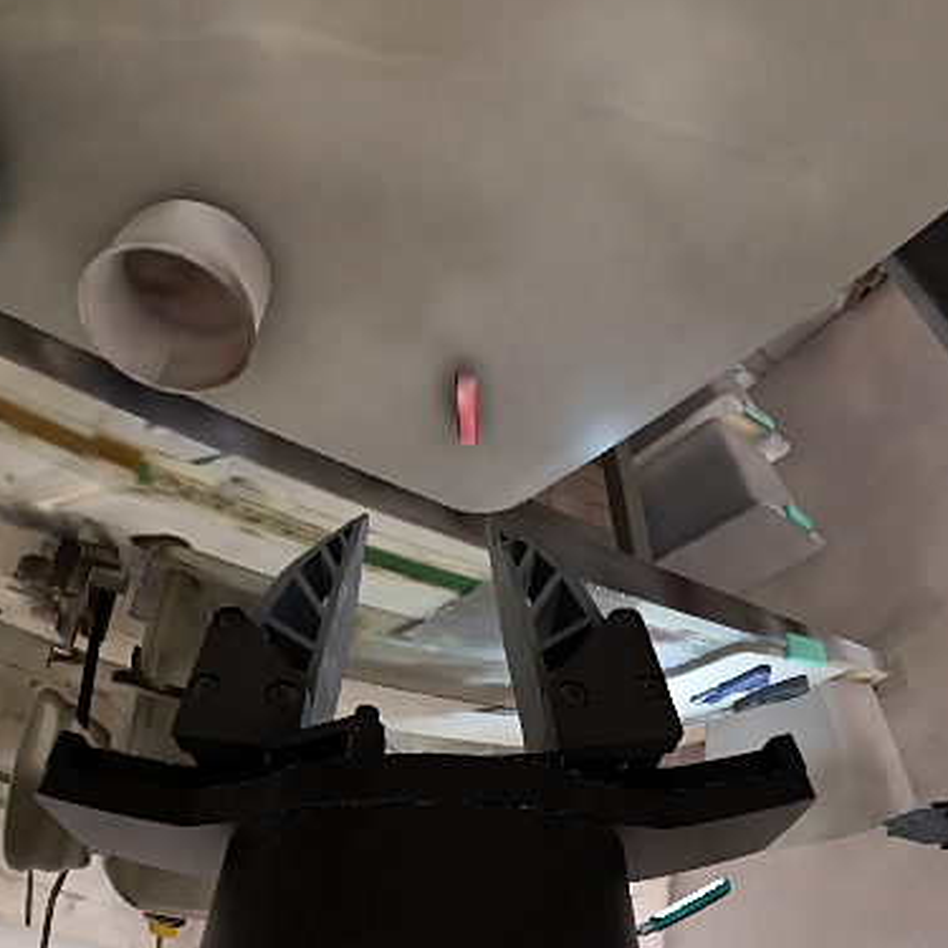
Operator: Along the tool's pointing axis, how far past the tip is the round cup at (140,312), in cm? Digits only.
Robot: 5.1
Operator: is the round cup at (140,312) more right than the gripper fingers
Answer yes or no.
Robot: No
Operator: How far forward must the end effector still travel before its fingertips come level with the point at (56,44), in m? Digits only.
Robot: 0.017
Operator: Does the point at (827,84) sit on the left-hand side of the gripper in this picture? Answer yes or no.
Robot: No
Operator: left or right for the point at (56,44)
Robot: left
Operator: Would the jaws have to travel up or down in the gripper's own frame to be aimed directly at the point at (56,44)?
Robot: up
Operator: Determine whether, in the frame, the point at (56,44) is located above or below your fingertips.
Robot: Above
